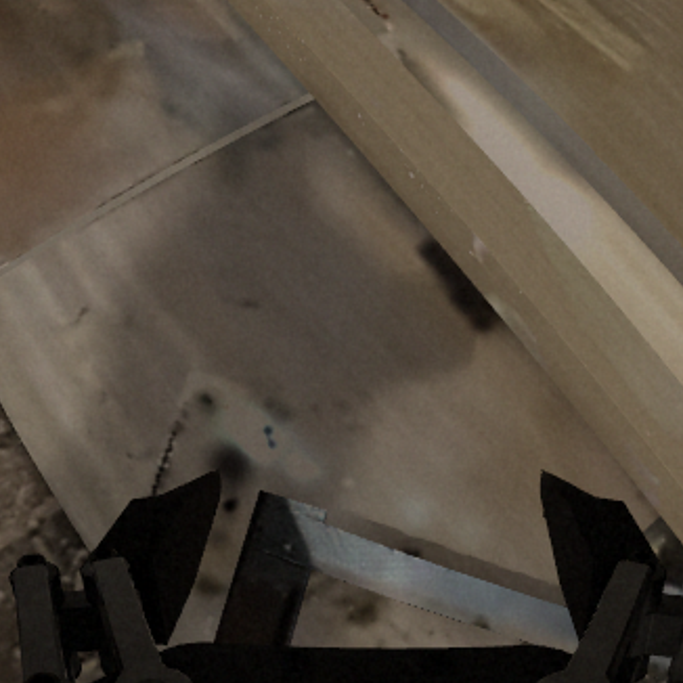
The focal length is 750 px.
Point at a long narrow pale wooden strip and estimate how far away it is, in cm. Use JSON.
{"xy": [535, 311], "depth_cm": 32.6}
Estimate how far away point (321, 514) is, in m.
0.285
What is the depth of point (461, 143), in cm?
35.1
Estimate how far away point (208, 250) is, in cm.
33.6
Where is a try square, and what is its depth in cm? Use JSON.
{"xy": [260, 581], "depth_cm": 27.0}
